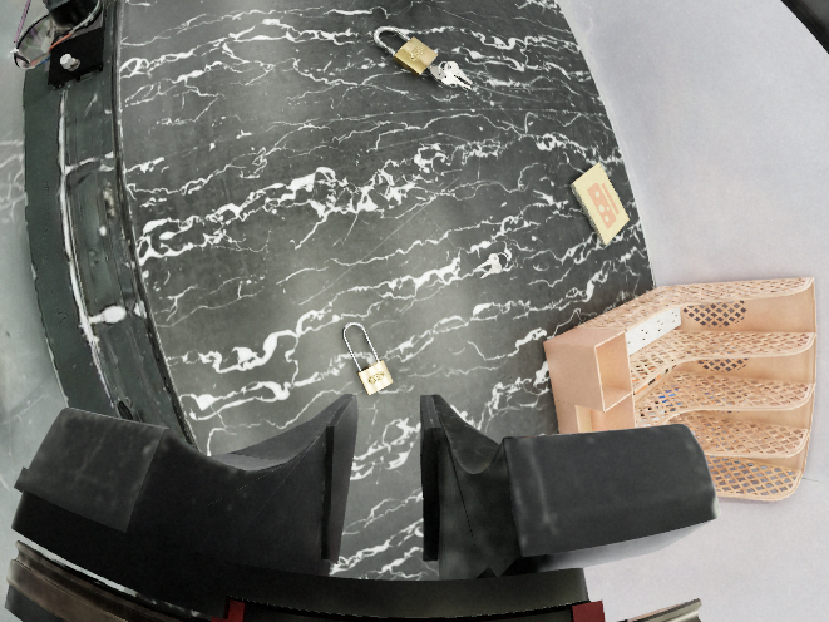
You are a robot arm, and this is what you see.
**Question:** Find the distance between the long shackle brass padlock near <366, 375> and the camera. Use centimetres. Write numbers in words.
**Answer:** Thirty-eight centimetres.

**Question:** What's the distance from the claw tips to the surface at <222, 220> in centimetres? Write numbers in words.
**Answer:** Twenty-nine centimetres.

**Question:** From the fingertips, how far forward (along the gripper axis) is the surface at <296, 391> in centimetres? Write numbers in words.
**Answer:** Thirteen centimetres.

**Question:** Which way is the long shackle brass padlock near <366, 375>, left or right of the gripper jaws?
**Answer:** Left.

